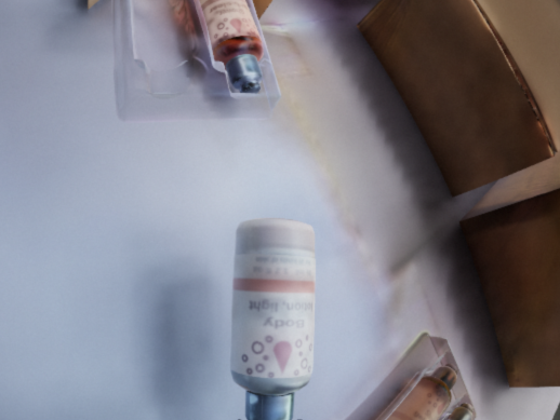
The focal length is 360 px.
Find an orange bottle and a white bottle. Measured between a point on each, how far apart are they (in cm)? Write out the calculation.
Orange bottle: pixel (228, 26), depth ≈ 17.2 cm
White bottle: pixel (258, 313), depth ≈ 10.5 cm
Gap in the image plane ≈ 12.1 cm
Depth gap = 17.2 - 10.5 = 6.7 cm
Straight-line distance = √(gap in the image plane² + depth gap²) = √(12.1² + 6.7²) = 13.8 cm
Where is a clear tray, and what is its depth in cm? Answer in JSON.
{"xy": [162, 67], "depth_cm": 17.8}
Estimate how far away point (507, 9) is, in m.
0.179
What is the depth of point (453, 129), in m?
0.232
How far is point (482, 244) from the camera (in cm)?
23.0
